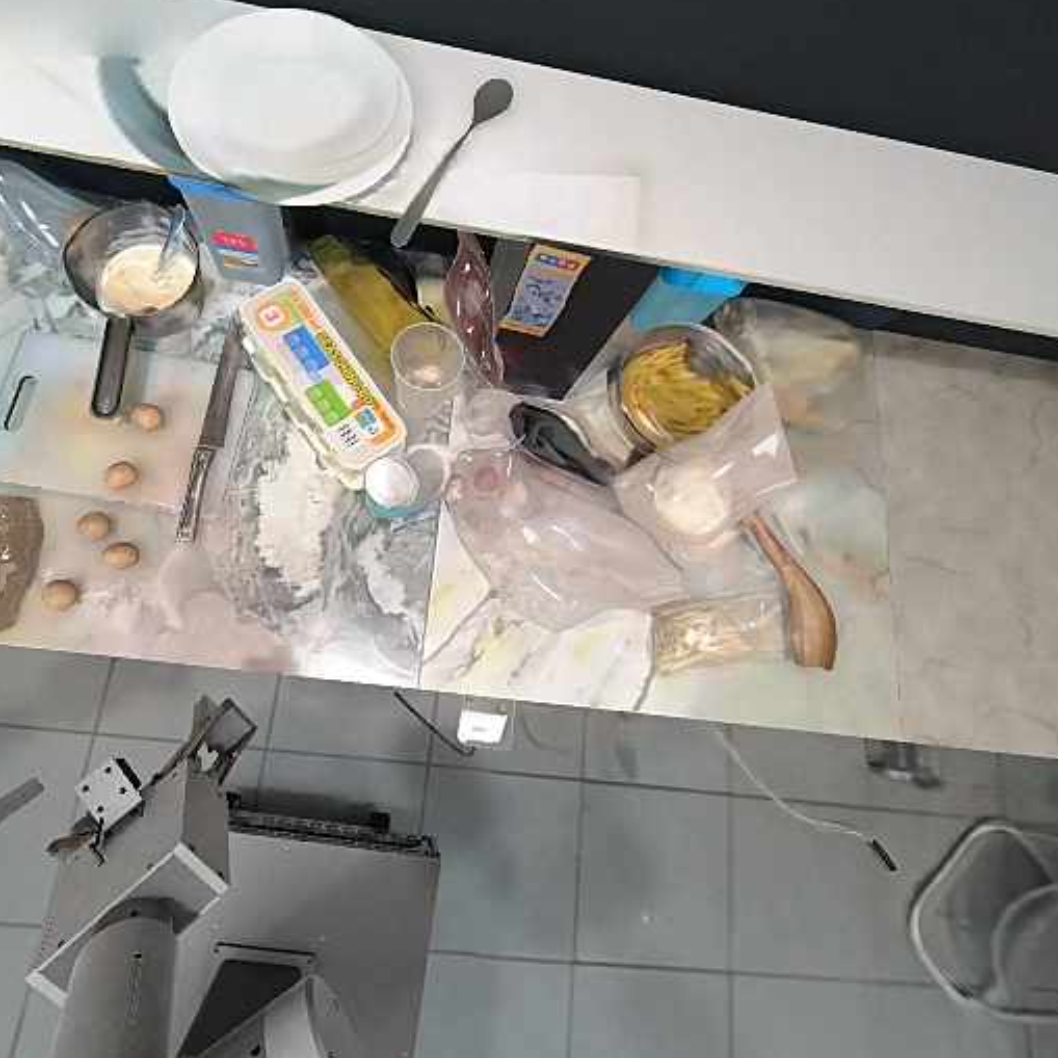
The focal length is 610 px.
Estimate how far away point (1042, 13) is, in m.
0.502
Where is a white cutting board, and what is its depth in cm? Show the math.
Position in the image: (61, 375)
Opposite edges: (0, 401), (199, 440)
Size in pixels = sqrt((199 - 0)**2 + (440 - 401)**2) = 203 px
Actual size ~ 24.1 cm
Depth = focal length * actual size / size in pixels = 610 * 24.1 / 203 = 72.4 cm
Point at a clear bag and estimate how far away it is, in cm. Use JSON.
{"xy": [36, 204], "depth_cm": 74.4}
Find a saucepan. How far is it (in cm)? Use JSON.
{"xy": [129, 260], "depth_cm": 78.9}
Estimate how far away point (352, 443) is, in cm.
70.8
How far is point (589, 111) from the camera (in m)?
0.579
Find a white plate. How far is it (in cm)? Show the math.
Position in the image: (314, 107)
Opposite edges: (168, 107), (413, 107)
Size in pixels = 413 - 168 = 245 px
Actual size ~ 20.1 cm
Depth = focal length * actual size / size in pixels = 610 * 20.1 / 245 = 50.0 cm
